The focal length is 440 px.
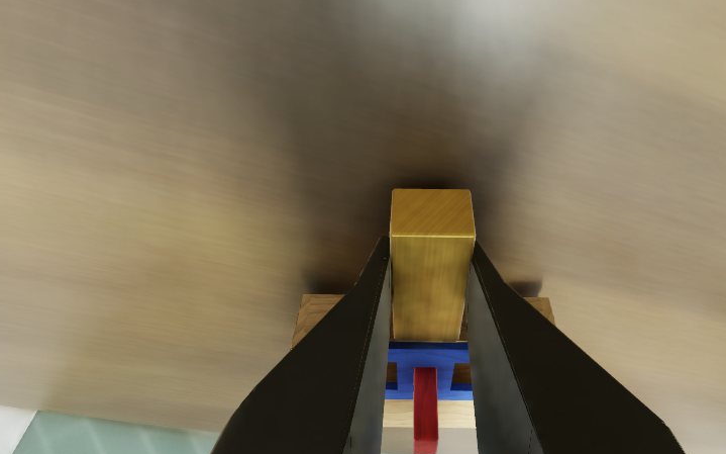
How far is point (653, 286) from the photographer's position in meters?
0.16

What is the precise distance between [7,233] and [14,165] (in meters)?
0.04

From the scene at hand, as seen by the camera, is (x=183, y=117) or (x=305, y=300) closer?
(x=183, y=117)

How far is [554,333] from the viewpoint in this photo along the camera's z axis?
8.4cm

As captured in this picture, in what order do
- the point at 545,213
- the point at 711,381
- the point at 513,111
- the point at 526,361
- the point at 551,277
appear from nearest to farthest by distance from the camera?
the point at 526,361 → the point at 513,111 → the point at 545,213 → the point at 551,277 → the point at 711,381

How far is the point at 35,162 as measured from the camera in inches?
5.53

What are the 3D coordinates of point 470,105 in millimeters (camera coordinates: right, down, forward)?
(28, -31, 111)

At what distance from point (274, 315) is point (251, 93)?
10.6 cm

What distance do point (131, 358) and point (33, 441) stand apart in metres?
0.12

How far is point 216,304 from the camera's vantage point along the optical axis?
0.623 ft

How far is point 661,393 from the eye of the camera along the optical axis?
0.724 ft

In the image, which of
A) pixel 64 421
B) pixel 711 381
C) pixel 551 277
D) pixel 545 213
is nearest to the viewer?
pixel 545 213

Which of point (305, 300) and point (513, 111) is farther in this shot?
point (305, 300)

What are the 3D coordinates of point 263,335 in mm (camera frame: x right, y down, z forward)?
(-44, 49, 205)

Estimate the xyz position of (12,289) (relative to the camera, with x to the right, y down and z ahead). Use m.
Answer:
(-0.138, 0.025, 0.193)

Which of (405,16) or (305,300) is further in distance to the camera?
(305,300)

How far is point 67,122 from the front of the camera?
129 mm

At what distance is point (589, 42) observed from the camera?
9.5 centimetres

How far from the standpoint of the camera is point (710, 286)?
153mm

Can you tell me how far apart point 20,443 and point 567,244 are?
336 millimetres

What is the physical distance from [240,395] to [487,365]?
196 mm

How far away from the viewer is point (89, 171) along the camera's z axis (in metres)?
0.14

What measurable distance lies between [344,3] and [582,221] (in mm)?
97
